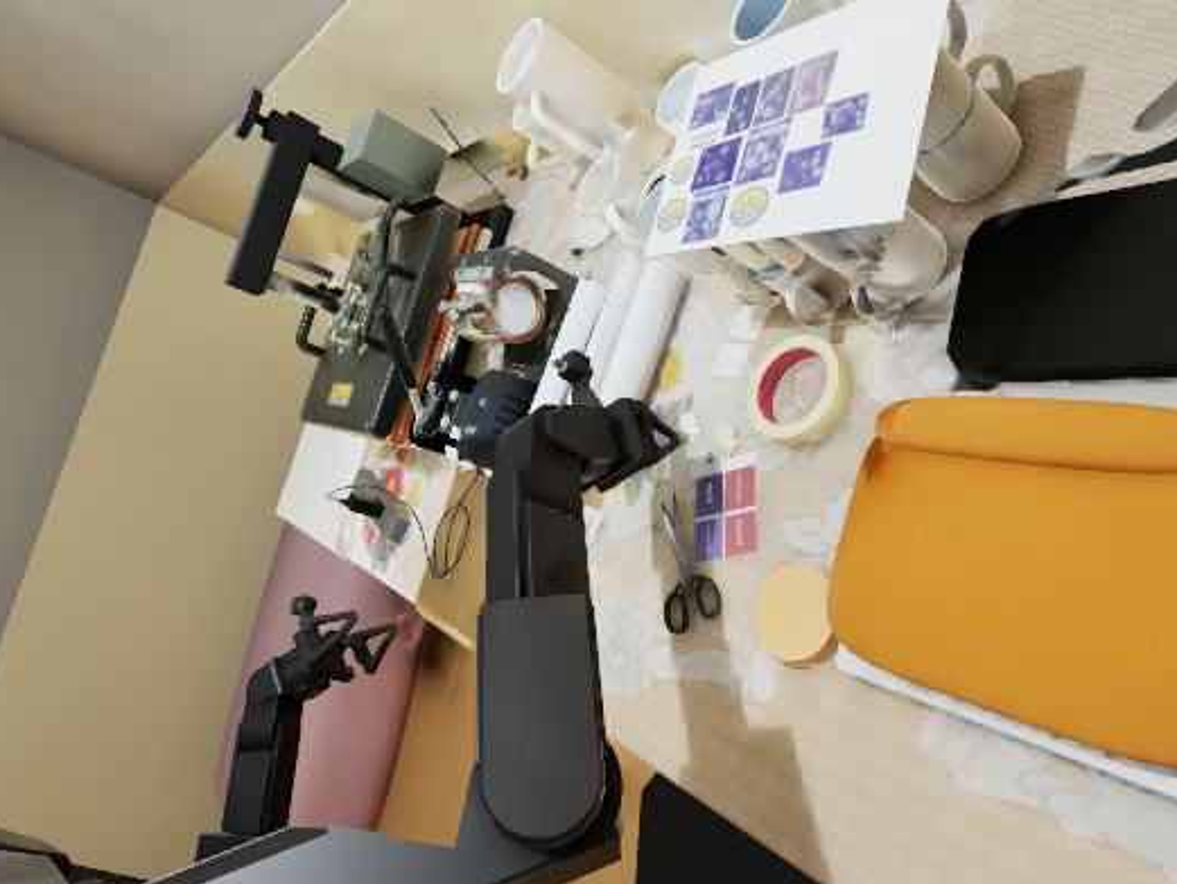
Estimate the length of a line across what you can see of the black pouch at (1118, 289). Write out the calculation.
True size ≈ 14.3 cm
Opposite edges: (1115, 190), (1122, 379)
Apparent size = √((1122 − 1115)² + (379 − 190)²) = 189 px
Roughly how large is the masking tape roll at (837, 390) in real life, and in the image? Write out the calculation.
True size ≈ 10.6 cm
Opposite edges: (775, 440), (825, 341)
Apparent size = √((825 − 775)² + (440 − 341)²) = 111 px
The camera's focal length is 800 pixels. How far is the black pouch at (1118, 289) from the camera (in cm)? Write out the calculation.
Depth = focal length × true size ÷ apparent size = 800 × 14.3 ÷ 189 = 60.5 cm
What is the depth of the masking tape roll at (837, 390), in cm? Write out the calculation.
Depth = focal length × true size ÷ apparent size = 800 × 10.6 ÷ 111 = 76.4 cm
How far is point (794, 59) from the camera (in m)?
0.700
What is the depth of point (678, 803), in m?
1.404
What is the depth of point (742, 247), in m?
0.728
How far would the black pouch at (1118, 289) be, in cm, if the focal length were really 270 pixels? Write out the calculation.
Depth = focal length × true size ÷ apparent size = 270 × 14.3 ÷ 189 = 20.4 cm
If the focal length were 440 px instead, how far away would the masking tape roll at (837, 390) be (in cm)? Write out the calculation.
Depth = focal length × true size ÷ apparent size = 440 × 10.6 ÷ 111 = 42.0 cm
